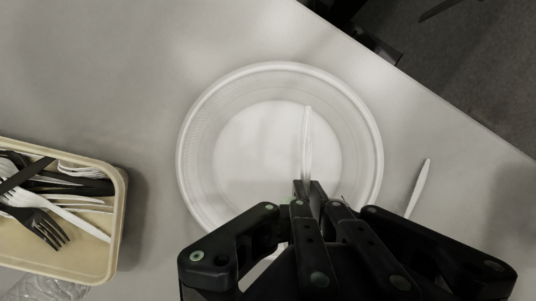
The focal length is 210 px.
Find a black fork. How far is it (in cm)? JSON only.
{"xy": [24, 216], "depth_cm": 24.2}
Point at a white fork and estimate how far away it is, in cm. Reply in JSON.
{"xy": [24, 195], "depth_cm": 23.6}
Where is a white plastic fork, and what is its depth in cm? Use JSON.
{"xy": [66, 171], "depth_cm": 23.2}
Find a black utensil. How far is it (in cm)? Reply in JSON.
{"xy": [108, 185], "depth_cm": 24.0}
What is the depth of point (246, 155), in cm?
24.6
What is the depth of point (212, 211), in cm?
24.6
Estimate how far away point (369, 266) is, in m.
0.073
